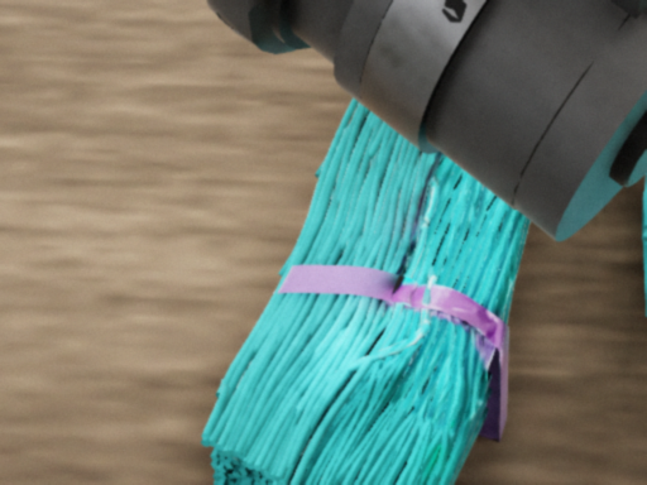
Between point column 335, row 63 and point column 5, row 138, the more distant from the lens is point column 5, row 138.
The depth of point column 238, row 49 is 0.71 m.
The camera is separated from point column 81, row 197 by 0.64 m.
The image puts point column 542, row 440 at a depth of 0.54 m.
